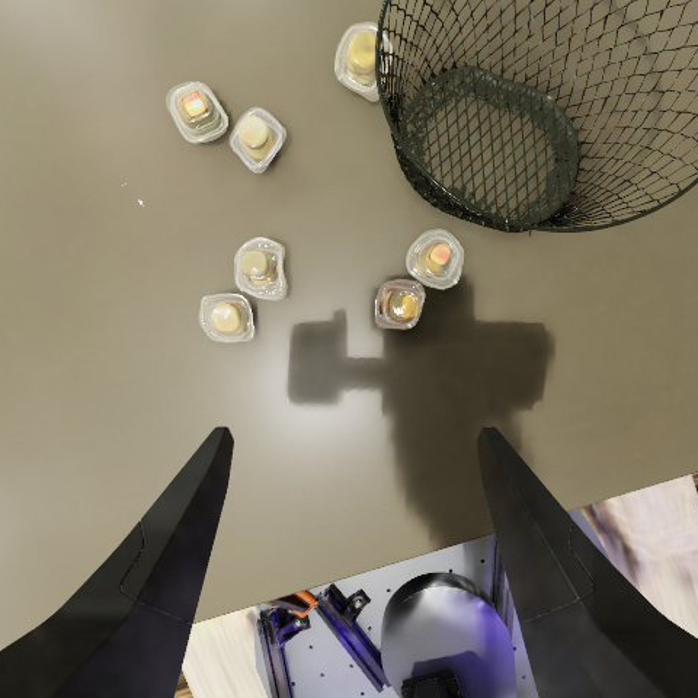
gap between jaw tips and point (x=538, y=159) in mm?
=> approx 292 millimetres
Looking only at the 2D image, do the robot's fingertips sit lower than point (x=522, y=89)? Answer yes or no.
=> Yes.
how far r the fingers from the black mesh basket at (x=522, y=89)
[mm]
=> Estimated at 316 millimetres.
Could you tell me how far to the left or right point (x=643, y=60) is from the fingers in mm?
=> 232 millimetres right to line up with point (x=643, y=60).
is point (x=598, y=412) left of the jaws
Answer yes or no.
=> No.
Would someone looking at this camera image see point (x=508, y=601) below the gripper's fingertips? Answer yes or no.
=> Yes.
